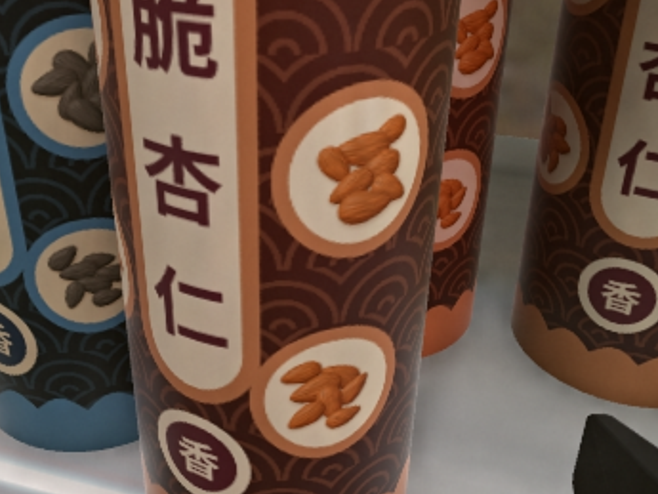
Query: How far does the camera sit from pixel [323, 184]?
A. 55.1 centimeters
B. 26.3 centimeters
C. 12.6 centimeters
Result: C
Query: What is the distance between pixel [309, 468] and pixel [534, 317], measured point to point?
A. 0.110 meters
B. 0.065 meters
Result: A
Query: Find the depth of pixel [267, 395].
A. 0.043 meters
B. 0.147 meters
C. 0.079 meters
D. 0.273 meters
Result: B
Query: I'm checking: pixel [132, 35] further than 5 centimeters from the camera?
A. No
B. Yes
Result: B
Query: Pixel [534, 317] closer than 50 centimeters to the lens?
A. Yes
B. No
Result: A
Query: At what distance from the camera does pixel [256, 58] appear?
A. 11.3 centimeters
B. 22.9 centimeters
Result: A
